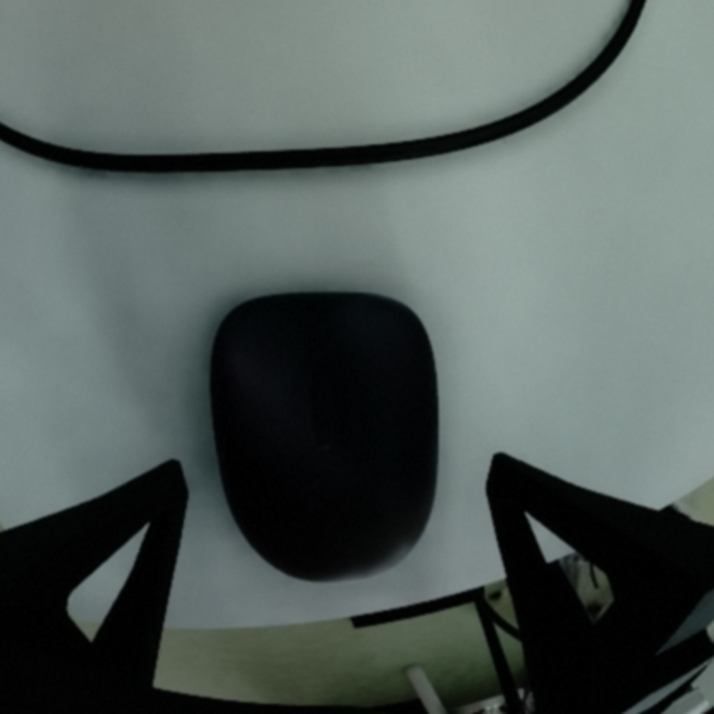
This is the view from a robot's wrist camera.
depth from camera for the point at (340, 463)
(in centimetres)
Estimated at 10.3 cm.
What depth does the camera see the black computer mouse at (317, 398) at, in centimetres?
I'd estimate 9.5 cm.
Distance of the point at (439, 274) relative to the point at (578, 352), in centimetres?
roughly 6.1 cm
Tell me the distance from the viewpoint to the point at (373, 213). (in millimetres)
112 mm.
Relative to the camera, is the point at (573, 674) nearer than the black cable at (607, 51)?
yes
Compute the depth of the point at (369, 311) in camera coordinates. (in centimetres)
I'd estimate 10.2 cm.
